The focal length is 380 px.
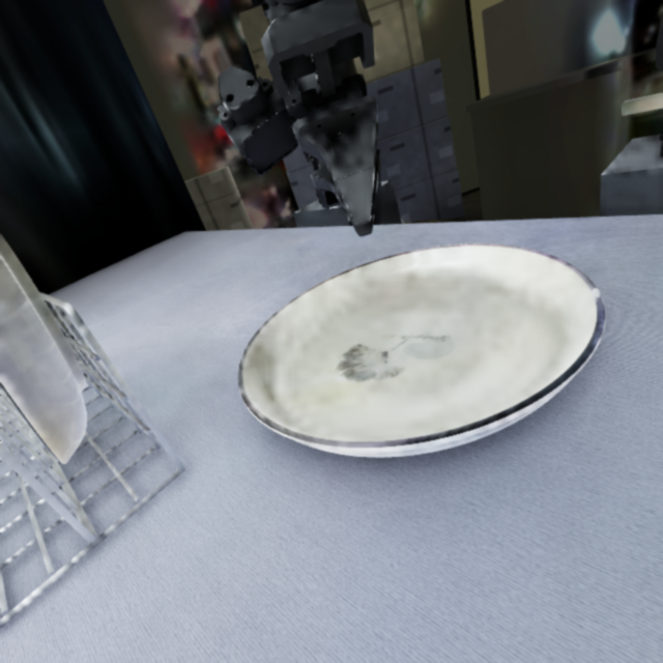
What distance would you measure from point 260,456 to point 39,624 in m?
0.101

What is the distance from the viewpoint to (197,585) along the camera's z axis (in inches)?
5.53

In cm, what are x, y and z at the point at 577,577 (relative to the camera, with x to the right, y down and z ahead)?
(6.9, 6.9, 10.7)

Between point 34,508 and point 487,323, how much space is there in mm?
262

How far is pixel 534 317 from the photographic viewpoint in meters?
0.197

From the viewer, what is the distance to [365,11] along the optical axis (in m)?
0.212

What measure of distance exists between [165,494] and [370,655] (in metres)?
0.121

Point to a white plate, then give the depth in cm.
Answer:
(467, 323), 21.9 cm

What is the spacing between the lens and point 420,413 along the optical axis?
16.8 cm

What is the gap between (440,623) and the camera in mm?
108

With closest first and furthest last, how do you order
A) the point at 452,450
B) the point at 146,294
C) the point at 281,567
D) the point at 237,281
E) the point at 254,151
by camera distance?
the point at 281,567
the point at 452,450
the point at 254,151
the point at 237,281
the point at 146,294

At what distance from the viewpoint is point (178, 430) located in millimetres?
229

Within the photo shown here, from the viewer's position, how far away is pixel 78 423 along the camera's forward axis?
0.647ft

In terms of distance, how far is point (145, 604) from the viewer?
140 millimetres

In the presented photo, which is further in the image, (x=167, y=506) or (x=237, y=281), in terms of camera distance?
(x=237, y=281)

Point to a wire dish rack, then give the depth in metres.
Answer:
(78, 511), 0.187 metres

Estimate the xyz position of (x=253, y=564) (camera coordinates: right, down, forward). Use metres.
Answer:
(-0.029, 0.085, 0.141)

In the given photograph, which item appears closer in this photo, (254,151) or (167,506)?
(167,506)

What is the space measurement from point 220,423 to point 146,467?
4.4 centimetres
